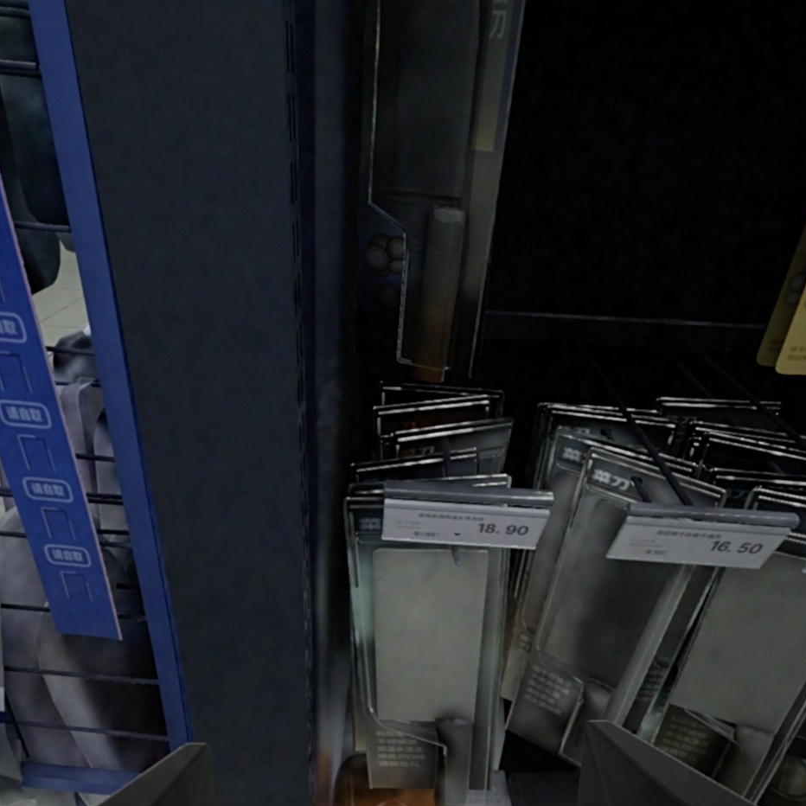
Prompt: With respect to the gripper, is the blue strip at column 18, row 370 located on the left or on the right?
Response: Pretty sure it's left.

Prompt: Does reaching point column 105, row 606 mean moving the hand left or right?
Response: Looks like left.

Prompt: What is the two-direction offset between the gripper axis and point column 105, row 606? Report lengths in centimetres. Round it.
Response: The in-plane displacement from the gripper axis to point column 105, row 606 amounts to 17 centimetres left and 13 centimetres down.

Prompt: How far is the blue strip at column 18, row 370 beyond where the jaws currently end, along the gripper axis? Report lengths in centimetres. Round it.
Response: It's 24 centimetres.

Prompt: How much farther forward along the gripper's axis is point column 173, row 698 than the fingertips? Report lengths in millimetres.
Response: 307 millimetres more.

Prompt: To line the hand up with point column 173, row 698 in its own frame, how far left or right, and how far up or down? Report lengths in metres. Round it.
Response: In the gripper's frame, pointing the fingers straight at point column 173, row 698 calls for a shift of 0.15 metres left and 0.21 metres down.

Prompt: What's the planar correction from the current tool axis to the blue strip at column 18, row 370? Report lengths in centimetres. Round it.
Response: Move the gripper 18 centimetres left and 2 centimetres up.

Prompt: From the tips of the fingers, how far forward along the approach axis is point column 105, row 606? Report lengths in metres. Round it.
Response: 0.28 metres more.

